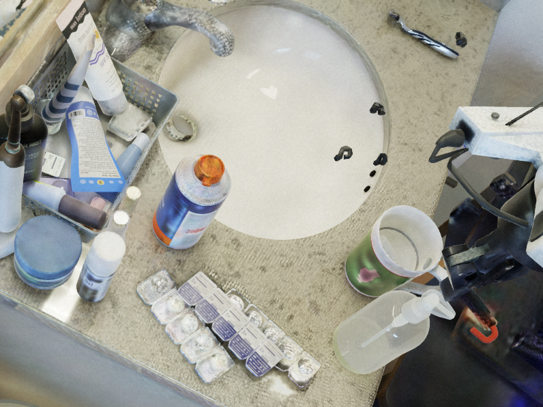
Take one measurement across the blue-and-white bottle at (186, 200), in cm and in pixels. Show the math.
Physical span ≈ 6.4 cm
Endpoints: (166, 188), (214, 217)
Apparent span = √((214 - 166)² + (217 - 188)²) = 56 px
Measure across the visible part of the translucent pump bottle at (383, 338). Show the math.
Physical span ≈ 7.1 cm
Endpoints: (365, 306), (395, 358)
Apparent span = √((395 - 365)² + (358 - 306)²) = 60 px
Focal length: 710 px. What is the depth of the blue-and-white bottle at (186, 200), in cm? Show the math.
Depth = focal length · physical span / apparent span = 710 · 6.4 / 56 = 81.1 cm
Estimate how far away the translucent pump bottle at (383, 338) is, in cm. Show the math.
Depth = focal length · physical span / apparent span = 710 · 7.1 / 60 = 84.0 cm
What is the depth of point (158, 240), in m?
0.889
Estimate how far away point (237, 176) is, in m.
1.126
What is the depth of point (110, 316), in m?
0.836
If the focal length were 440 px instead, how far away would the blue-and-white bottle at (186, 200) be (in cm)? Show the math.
Depth = focal length · physical span / apparent span = 440 · 6.4 / 56 = 50.3 cm
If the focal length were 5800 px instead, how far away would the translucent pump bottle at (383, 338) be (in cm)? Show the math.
Depth = focal length · physical span / apparent span = 5800 · 7.1 / 60 = 686.3 cm
